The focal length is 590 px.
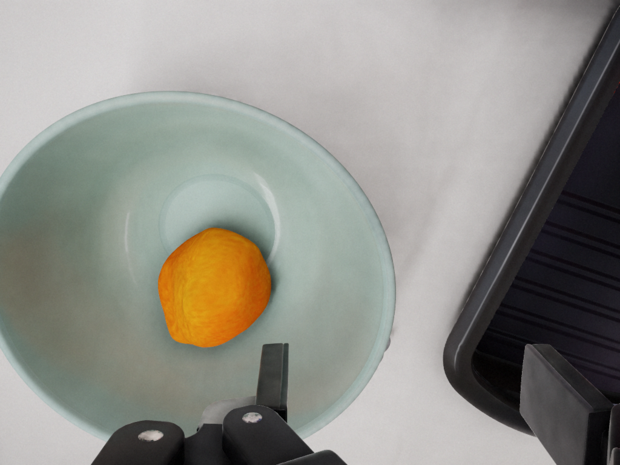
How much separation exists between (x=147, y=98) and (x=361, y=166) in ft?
0.433

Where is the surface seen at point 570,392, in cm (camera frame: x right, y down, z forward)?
(6.0, 3.7, 13.6)

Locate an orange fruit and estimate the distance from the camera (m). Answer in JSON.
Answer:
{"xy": [198, 307], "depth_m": 0.272}

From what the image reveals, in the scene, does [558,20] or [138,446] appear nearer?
[138,446]

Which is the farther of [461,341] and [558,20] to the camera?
[461,341]

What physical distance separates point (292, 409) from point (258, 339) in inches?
1.95

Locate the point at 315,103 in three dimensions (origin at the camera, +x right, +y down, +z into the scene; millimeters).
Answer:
(3, -65, 294)

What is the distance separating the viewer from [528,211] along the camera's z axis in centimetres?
28.1

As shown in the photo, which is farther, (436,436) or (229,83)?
(436,436)

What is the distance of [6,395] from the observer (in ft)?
1.200

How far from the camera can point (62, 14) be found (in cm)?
28.0

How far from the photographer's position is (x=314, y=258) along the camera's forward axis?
0.987 feet

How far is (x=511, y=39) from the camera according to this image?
28.1cm

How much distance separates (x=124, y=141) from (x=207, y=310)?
0.084 meters

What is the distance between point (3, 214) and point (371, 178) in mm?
173

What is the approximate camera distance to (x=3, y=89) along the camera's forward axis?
0.293 m

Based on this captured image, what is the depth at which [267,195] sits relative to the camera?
299 millimetres

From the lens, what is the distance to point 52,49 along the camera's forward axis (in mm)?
286
